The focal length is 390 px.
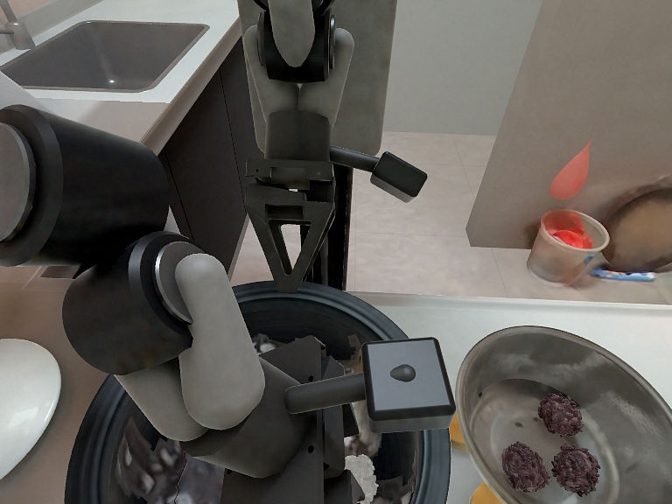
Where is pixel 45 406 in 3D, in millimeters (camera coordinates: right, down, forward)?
(-279, 149, 375)

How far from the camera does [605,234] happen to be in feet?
4.755

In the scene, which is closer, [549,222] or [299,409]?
[299,409]

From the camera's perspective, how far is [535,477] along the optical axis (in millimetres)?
313

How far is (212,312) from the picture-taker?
17.2 cm

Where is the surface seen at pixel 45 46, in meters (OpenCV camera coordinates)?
(-0.849, -0.599, 1.136)

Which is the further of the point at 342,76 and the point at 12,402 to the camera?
the point at 12,402

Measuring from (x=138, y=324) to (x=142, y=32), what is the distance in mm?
1513

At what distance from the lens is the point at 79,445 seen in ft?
0.781

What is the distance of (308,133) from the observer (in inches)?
12.29

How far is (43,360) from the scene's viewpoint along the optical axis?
0.409 metres

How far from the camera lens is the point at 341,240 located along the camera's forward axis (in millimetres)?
784

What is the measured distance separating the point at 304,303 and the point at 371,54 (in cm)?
28.6

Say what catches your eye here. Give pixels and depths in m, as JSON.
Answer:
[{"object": "beige waste bin", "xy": [583, 235], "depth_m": 1.556}]

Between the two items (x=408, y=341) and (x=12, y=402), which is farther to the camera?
(x=12, y=402)

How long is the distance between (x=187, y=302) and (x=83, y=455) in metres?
0.149

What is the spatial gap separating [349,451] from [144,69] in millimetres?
1519

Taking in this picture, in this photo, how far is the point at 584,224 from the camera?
1.539 meters
